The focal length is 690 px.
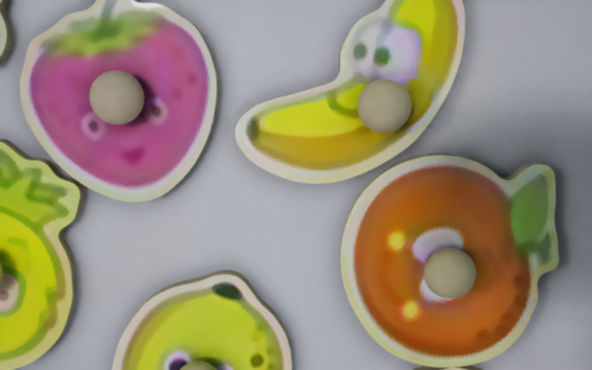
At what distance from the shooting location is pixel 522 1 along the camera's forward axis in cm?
17.2

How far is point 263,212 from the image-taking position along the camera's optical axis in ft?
0.60

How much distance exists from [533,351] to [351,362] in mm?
50

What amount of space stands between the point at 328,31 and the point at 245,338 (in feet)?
0.27

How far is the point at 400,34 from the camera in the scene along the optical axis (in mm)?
169

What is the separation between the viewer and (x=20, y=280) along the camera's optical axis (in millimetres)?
182

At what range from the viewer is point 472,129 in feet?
0.58

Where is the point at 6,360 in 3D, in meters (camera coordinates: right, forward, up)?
(-0.078, 0.186, -0.047)

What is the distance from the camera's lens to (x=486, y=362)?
7.49 inches

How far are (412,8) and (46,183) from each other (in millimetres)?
102

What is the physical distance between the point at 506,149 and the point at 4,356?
0.475 feet

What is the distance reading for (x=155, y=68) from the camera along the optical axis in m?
0.17

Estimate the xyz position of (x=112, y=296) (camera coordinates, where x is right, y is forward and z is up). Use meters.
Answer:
(-0.050, 0.187, -0.030)

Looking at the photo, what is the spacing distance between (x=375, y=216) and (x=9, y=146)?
0.313 feet

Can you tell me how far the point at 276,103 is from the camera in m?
0.17

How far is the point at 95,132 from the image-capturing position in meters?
0.17

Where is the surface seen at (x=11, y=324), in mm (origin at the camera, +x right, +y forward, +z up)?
(-76, 184, -37)

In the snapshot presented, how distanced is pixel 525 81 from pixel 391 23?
0.04m
